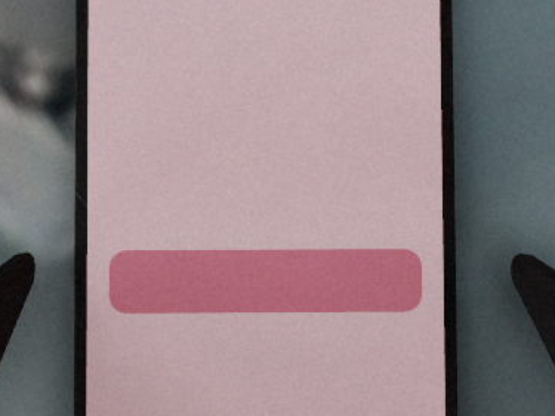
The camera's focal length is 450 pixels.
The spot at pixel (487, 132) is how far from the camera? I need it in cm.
Estimated at 11 centimeters.

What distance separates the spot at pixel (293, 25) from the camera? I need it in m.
The spot at pixel (293, 25) sits about 0.10 meters away.

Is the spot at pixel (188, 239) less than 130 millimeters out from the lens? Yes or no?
Yes

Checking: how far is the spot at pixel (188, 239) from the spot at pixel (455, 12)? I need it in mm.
About 86 millimeters apart.

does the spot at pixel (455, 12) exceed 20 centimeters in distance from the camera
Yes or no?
No

